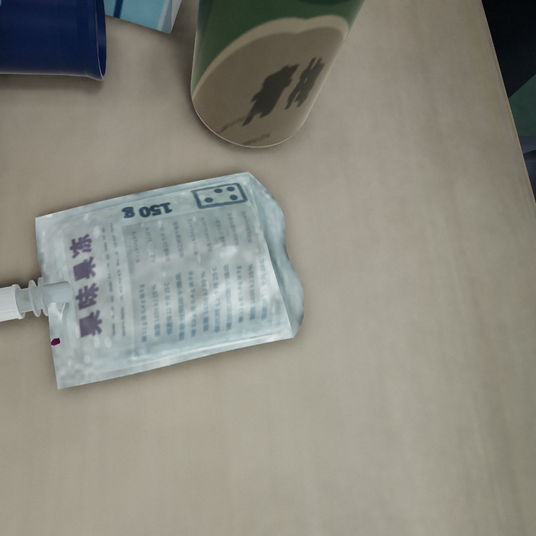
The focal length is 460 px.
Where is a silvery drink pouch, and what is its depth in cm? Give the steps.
Location: (158, 274)
Edges: (19, 309), (286, 249)
Size in pixels = sqrt((286 - 19)**2 + (309 - 249)**2) = 274 px
Physical size ~ 12.3 cm
Depth = focal length * physical size / size in pixels = 460 * 12.3 / 274 = 20.6 cm
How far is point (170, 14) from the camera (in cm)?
24.9
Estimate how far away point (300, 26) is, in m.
0.164
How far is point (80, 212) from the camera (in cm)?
21.5
